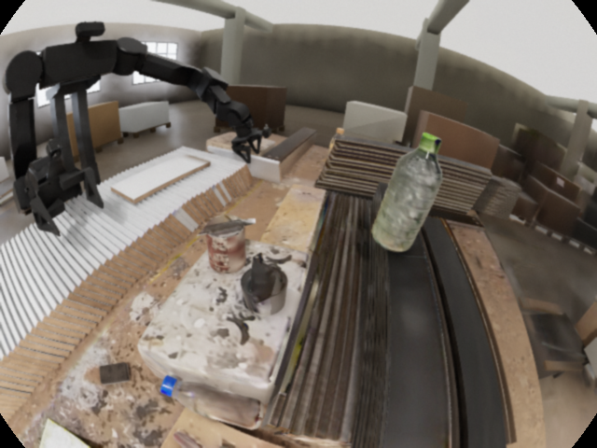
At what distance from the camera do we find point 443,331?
345 millimetres

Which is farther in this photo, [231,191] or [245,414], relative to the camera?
[231,191]

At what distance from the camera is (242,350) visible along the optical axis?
0.908 feet

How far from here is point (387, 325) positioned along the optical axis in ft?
0.911

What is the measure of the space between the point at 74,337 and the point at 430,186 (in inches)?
25.55

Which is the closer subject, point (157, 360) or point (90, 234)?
point (157, 360)

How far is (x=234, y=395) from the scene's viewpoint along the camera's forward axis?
0.261 metres

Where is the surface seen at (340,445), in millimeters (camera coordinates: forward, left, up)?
(219, -55, -286)

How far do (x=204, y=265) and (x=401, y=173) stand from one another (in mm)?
352

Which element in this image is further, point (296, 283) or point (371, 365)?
point (296, 283)

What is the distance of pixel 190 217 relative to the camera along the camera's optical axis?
58.2 centimetres

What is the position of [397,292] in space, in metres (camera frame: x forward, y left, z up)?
(0.315, -0.140, -0.097)

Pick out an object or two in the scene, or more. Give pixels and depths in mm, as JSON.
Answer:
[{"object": "green capped clear bottle", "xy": [423, 178], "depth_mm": 312}, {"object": "black strip", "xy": [411, 316], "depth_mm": 279}, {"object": "dark strips", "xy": [373, 358], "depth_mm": 273}]

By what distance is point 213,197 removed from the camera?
2.126 ft

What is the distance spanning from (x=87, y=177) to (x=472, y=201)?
1158 millimetres

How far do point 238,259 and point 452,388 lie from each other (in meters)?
0.398

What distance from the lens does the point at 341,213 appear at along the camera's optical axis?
0.678 m

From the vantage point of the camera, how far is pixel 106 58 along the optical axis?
47.2 centimetres
